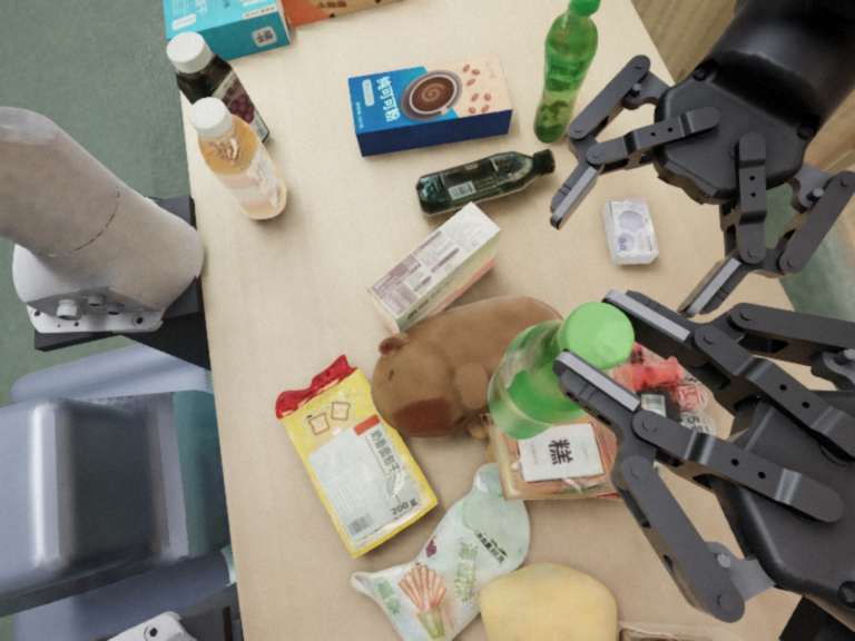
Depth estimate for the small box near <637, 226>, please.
Estimated at 22.7 inches.
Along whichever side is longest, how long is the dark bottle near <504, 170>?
It's 6.4 inches long.
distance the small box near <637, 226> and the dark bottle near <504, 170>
The distance is about 7.0 inches.
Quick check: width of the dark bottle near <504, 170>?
Just about 1.9 inches.
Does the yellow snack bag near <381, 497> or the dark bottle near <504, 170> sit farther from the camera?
The dark bottle.
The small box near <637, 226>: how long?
Maybe 3.3 inches.
